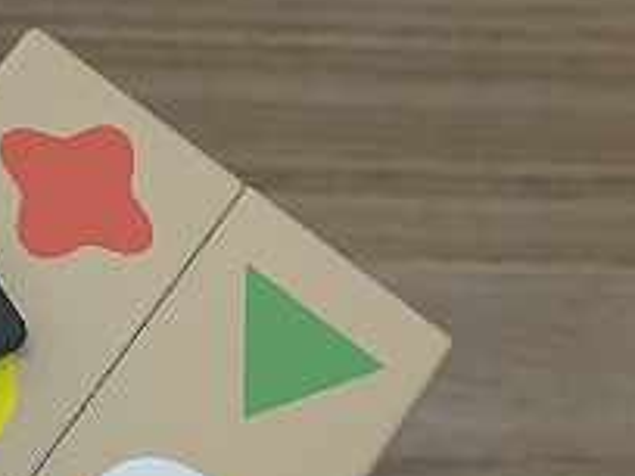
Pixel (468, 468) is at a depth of 0.58 meters.
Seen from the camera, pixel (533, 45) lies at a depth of 0.63 meters.
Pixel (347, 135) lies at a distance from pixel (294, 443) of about 0.25 meters.
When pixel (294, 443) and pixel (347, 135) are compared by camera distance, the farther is pixel (347, 135).
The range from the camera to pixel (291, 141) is 0.62 meters.
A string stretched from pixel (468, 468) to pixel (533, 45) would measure 0.08 meters.
